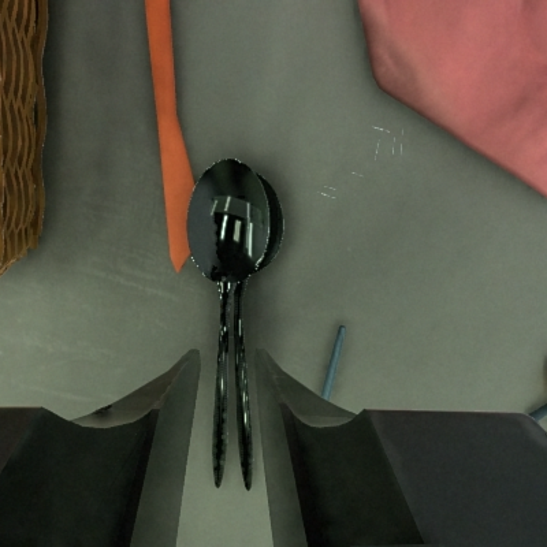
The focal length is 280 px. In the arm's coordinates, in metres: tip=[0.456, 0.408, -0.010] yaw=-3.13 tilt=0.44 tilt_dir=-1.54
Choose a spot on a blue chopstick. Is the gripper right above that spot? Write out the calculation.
Blue chopstick: pixel (341, 335)
Where the gripper would land: (228, 344)
Error right in the picture ≈ 0.063 m
Error up in the picture ≈ -0.002 m
Picture right, in the arm's axes = (cos(yaw), sin(yaw)) = (cos(-3.13), sin(-3.13)) = (-1.000, -0.012)
Picture up, in the arm's axes = (-sin(yaw), cos(yaw)) = (0.012, -1.000)
Move = error right · picture right + error up · picture up = 0.063 · (-1.000, -0.012) + (-0.002) · (0.012, -1.000) = (-0.063, 0.001) m
Target = tip + move = (0.456, 0.408) + (-0.063, 0.001) = (0.393, 0.409) m
Distance to move = √((-0.063)² + 0.001²) = 0.063 m
Lined up (within 0.02 m)? 0.063 ≥ 0.02, so no
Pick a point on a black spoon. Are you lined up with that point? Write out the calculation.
Black spoon: pixel (222, 192)
Where the gripper would land: (228, 344)
Error right in the picture ≈ -0.003 m
Error up in the picture ≈ 0.074 m
Picture right, in the arm's axes = (cos(yaw), sin(yaw)) = (cos(-3.13), sin(-3.13)) = (-1.000, -0.012)
Picture up, in the arm's axes = (-sin(yaw), cos(yaw)) = (0.012, -1.000)
Move = error right · picture right + error up · picture up = -0.003 · (-1.000, -0.012) + 0.074 · (0.012, -1.000) = (0.004, -0.074) m
Target = tip + move = (0.456, 0.408) + (0.004, -0.074) = (0.460, 0.334) m
Distance to move = √(0.004² + (-0.074)²) = 0.074 m
Lined up (within 0.02 m)? 0.074 ≥ 0.02, so no
